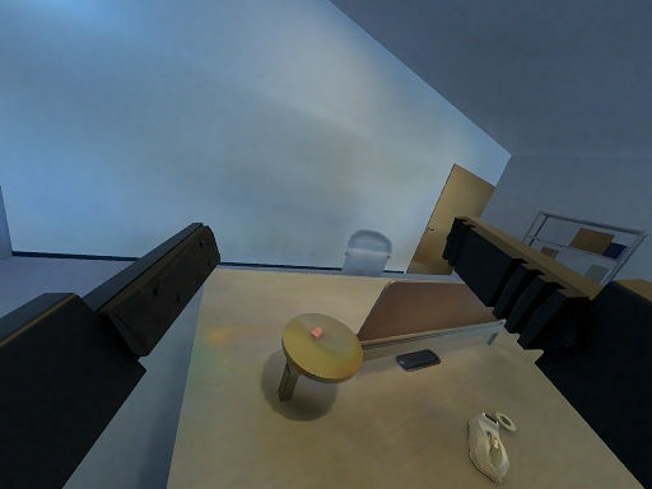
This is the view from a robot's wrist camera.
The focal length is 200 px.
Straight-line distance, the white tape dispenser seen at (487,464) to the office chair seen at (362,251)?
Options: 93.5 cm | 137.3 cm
137.3 cm
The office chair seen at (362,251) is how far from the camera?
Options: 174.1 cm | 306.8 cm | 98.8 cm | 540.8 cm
174.1 cm
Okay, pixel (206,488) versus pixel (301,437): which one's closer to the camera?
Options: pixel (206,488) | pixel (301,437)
pixel (206,488)
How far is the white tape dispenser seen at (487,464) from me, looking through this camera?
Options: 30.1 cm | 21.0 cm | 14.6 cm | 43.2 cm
43.2 cm
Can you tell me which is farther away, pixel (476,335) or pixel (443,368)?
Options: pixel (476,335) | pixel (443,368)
pixel (476,335)
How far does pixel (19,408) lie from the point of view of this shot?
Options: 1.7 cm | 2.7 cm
2.7 cm
